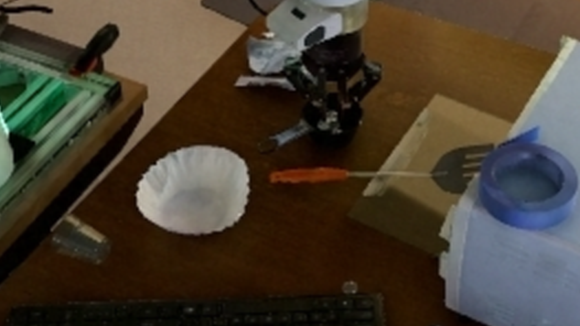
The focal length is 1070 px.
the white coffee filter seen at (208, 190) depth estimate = 5 ft
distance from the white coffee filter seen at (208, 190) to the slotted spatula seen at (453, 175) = 1 ft
